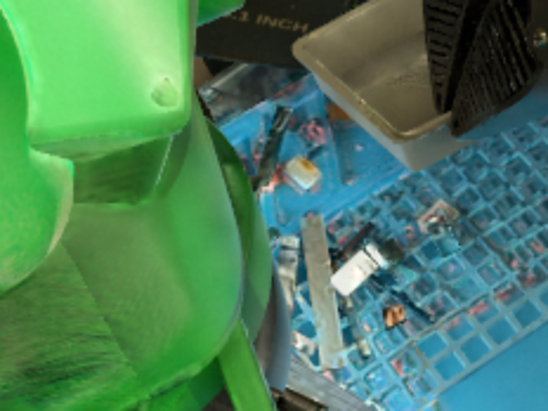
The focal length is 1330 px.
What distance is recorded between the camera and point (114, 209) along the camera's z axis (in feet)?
0.640

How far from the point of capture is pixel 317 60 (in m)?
0.399

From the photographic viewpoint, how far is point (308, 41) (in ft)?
1.293

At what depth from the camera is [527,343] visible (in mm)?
402

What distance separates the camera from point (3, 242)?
0.583 ft

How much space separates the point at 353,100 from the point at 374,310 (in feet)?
0.241

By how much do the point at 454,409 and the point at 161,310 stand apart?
0.654 ft

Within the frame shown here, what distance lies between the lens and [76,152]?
18.3cm

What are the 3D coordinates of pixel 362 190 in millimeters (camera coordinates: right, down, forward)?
(29, -5, 431)

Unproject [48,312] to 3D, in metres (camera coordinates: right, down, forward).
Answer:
(-0.034, 0.016, 0.203)

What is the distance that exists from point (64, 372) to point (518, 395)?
209 millimetres

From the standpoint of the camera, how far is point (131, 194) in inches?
7.66

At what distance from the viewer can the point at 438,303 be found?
1.355 ft

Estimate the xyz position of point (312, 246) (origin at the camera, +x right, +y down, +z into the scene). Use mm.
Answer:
(12, 13, 421)

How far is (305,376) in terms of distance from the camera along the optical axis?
0.403 meters
